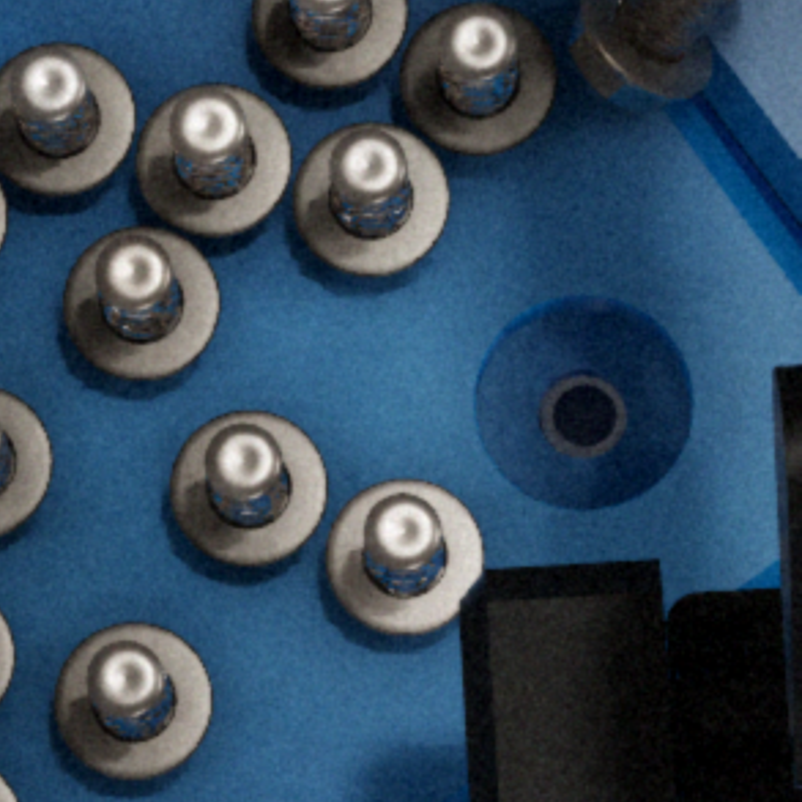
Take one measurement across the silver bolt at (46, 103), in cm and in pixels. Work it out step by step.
Real span ≈ 1.6 cm
Edge pixels: (16, 114), (89, 89)
Span in the image = √((89 - 16)² + (114 - 89)²) = 77 px
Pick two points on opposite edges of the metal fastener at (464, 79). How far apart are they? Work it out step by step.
Real span ≈ 3.3 cm
Edge pixels: (400, 79), (558, 79)
Span in the image = 558 - 400 = 158 px
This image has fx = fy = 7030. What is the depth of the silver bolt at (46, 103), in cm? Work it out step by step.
Distance = focal length × real span / span in the image = 7030 × 1.6 / 77 = 146.1 cm
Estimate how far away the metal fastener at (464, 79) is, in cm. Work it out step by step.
Distance = focal length × real span / span in the image = 7030 × 3.3 / 158 = 146.8 cm
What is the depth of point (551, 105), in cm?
147.1
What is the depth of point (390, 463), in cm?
147.5
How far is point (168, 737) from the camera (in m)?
1.455
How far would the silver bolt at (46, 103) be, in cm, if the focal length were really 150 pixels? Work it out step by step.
Distance = focal length × real span / span in the image = 150 × 1.6 / 77 = 3.1 cm
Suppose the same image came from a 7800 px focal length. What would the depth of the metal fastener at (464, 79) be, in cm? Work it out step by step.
Distance = focal length × real span / span in the image = 7800 × 3.3 / 158 = 162.9 cm
